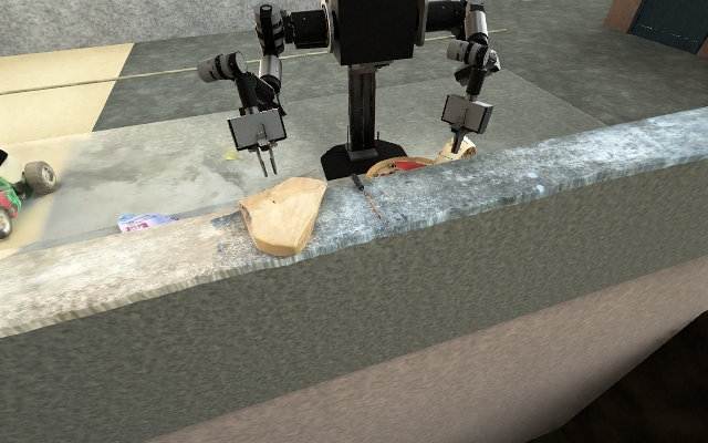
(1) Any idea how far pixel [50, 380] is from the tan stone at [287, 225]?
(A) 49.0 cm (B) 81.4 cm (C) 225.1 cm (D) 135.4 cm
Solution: (B) 81.4 cm
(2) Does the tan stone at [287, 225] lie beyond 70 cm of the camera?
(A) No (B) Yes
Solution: (B) Yes
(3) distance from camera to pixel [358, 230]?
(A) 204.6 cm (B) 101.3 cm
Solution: (B) 101.3 cm
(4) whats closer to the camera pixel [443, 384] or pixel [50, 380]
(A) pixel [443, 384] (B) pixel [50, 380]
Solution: (B) pixel [50, 380]
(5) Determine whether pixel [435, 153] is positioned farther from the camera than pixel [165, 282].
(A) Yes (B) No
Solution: (A) Yes
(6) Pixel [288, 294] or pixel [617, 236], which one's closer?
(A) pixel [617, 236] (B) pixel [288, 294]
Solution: (B) pixel [288, 294]
